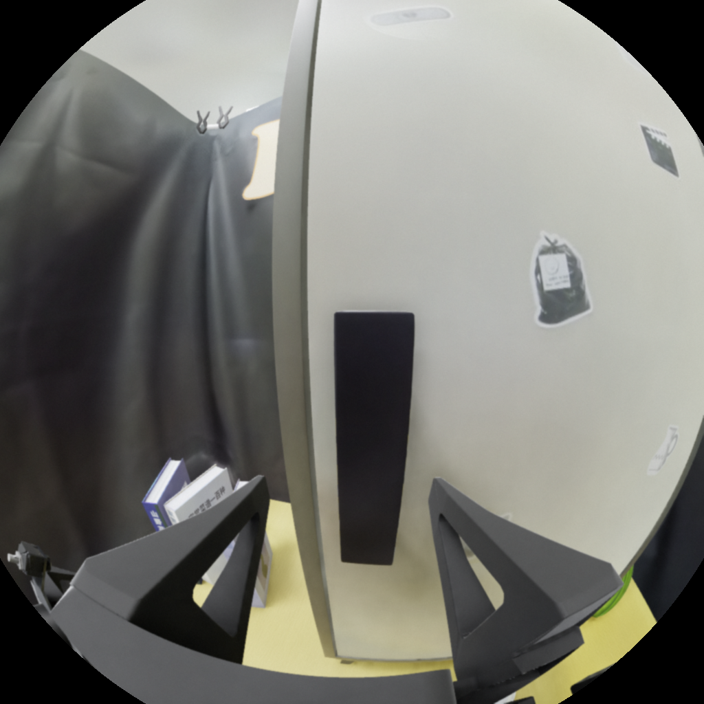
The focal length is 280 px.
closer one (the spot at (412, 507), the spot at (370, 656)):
the spot at (412, 507)
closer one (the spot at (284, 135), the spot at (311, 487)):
the spot at (284, 135)
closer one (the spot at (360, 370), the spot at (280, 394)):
the spot at (360, 370)
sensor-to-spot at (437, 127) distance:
10.7 centimetres
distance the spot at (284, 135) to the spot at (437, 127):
8.2 centimetres
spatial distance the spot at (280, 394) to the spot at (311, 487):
6.3 centimetres
